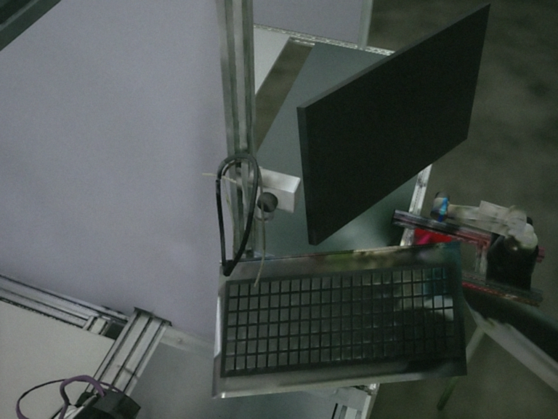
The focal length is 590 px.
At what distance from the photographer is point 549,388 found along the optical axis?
2.00 m

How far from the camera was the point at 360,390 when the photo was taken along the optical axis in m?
1.19

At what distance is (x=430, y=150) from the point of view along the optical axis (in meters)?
0.90

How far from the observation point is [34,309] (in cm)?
132.8

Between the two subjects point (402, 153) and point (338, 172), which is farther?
point (402, 153)

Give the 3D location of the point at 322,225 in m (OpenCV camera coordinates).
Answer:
(0.059, 0.021, 0.798)

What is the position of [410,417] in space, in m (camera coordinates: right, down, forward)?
(0.432, 0.681, 1.928)

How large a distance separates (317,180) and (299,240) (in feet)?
2.44

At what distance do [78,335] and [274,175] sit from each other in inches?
28.59

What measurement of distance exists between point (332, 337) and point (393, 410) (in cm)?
122.3

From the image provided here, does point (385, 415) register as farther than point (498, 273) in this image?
Yes

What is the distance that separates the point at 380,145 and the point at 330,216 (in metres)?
0.12

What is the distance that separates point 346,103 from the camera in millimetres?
692

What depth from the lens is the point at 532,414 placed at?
76.39 inches

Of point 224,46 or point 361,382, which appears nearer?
point 224,46

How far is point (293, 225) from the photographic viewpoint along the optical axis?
1.50 meters

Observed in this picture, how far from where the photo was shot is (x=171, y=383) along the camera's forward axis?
1.19 m
